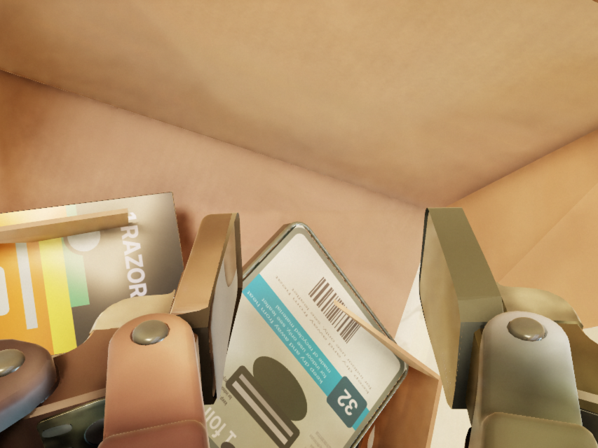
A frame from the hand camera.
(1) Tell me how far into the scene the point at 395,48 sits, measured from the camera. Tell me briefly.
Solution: I'd estimate 25.3 cm.
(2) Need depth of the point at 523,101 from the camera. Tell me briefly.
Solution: It's 26.8 cm away.
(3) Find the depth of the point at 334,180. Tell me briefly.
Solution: 38.6 cm from the camera.
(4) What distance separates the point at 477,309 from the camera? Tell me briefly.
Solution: The camera is 9.5 cm from the point at 477,309.
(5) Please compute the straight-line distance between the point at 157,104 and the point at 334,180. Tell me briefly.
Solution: I get 11.6 cm.
